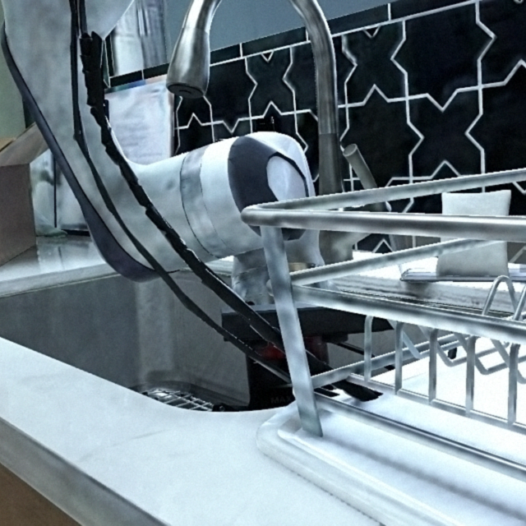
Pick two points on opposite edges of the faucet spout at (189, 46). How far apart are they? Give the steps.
Physical size: about 3.8 cm
Edges: (175, 44), (209, 49)
Size in pixels = sqrt((209 - 175)^2 + (49 - 44)^2) = 34 px
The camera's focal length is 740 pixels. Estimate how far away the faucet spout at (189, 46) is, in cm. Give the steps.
Distance = focal length * physical size / size in pixels = 740 * 3.8 / 34 = 82.7 cm
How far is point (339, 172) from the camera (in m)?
0.964
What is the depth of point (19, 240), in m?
1.404
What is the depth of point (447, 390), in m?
0.459
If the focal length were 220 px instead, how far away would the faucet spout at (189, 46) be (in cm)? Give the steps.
Distance = focal length * physical size / size in pixels = 220 * 3.8 / 34 = 24.6 cm
